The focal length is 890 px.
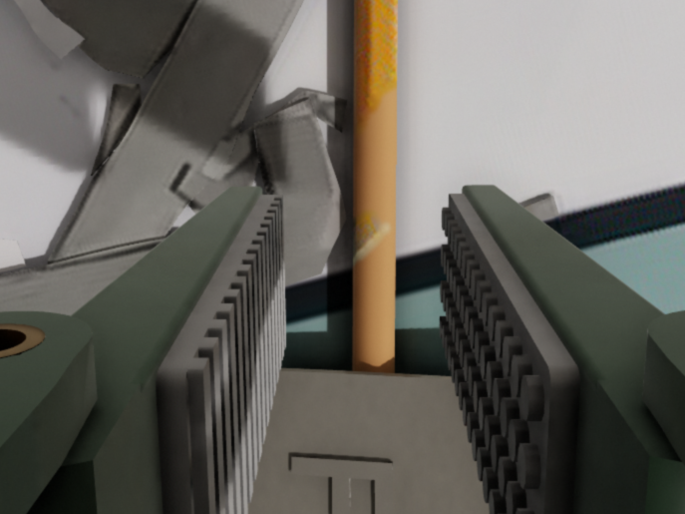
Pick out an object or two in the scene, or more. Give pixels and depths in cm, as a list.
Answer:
- small thin scrap (51,36): 16.1 cm
- orange pencil (372,266): 15.8 cm
- flat grey scrap (133,11): 16.0 cm

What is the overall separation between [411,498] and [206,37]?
0.295 ft

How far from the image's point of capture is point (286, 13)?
0.16m

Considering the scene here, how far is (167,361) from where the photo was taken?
6.1 centimetres

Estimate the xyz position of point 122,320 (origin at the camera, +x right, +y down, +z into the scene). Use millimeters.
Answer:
(-16, 5, 66)

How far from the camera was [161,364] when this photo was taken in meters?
0.06

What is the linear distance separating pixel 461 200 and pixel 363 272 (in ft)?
0.15

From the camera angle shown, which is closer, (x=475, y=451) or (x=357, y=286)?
(x=475, y=451)

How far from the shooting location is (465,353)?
9.6 cm

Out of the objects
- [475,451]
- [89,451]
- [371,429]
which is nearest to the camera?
[89,451]

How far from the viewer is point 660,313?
0.07 metres

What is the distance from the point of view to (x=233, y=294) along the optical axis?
76mm

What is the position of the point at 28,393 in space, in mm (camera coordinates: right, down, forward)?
(-14, 6, 41)

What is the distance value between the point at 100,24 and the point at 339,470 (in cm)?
9.1

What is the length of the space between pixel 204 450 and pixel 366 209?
0.10 m

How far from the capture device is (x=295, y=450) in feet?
0.53

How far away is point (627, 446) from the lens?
0.05 m

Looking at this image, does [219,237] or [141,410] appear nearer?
[141,410]
